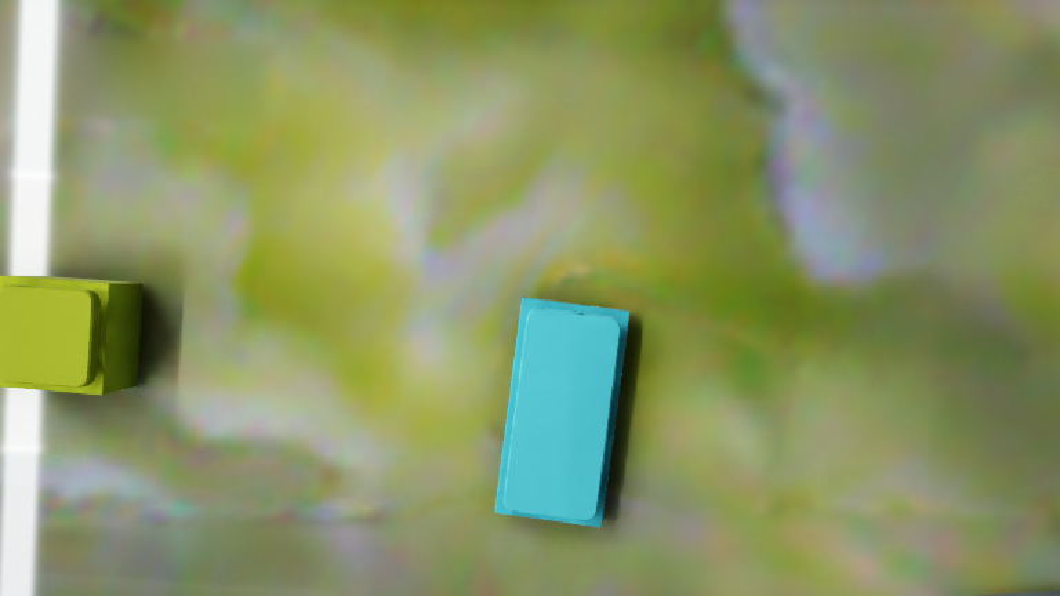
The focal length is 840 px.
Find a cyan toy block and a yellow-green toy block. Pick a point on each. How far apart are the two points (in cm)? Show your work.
Cyan toy block: pixel (558, 451), depth ≈ 12.0 cm
Yellow-green toy block: pixel (71, 338), depth ≈ 11.6 cm
Gap in the image plane ≈ 6.9 cm
Depth gap = 12.0 − 11.6 = 0.4 cm
Straight-line distance = √(gap in the image plane² + depth gap²) = √(6.9² + 0.4²) = 6.9 cm
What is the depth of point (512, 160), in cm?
12.5
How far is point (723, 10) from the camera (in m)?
0.123
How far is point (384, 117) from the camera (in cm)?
12.6
